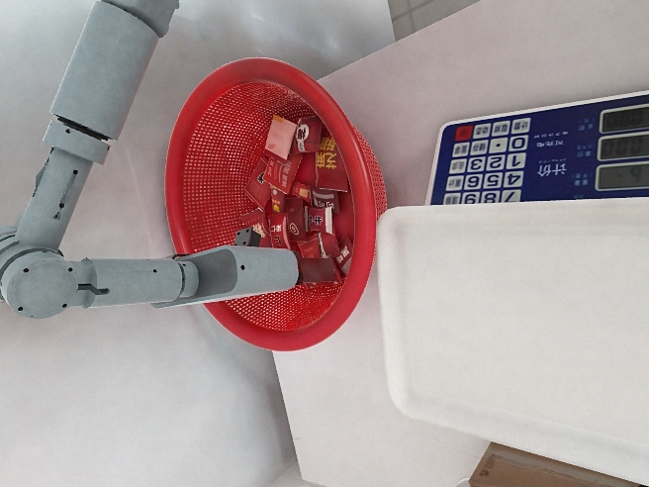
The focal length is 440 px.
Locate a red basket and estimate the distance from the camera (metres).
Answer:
[242,73], 0.493 metres

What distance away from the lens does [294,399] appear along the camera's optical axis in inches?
28.59

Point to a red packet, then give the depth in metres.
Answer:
(279, 176), 0.621 metres

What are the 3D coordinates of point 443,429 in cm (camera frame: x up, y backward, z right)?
(-23.8, -56.2, 15.3)

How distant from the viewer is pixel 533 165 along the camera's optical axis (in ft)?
1.29

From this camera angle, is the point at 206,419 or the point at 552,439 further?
the point at 206,419

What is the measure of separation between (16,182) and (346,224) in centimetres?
39.4

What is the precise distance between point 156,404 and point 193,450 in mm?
102

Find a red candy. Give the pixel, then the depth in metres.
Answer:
(276, 230), 0.648 metres

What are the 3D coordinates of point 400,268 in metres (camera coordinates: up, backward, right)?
(-0.025, -0.438, 0.076)

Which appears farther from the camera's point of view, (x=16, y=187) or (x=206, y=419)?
(x=206, y=419)

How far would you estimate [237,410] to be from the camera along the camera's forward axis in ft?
2.38

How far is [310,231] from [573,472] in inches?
16.12

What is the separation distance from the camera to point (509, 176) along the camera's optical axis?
1.317 feet

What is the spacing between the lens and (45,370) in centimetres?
51.1

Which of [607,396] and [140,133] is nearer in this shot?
[607,396]

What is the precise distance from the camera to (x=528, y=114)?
1.360 feet

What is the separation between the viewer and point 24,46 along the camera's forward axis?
52.9cm

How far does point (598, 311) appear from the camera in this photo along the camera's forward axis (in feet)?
1.11

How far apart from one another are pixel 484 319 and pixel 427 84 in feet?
0.88
